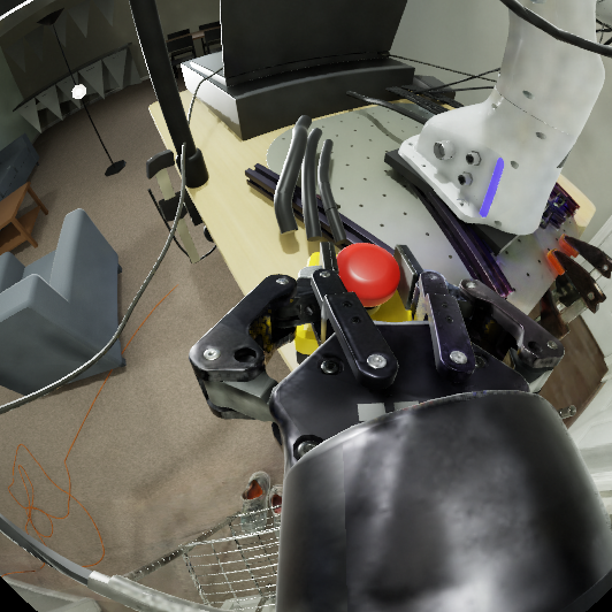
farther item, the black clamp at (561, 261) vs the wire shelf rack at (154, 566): The wire shelf rack.
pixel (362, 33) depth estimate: 407 millimeters.
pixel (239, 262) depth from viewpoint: 322 millimeters.
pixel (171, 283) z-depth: 1612 millimeters.
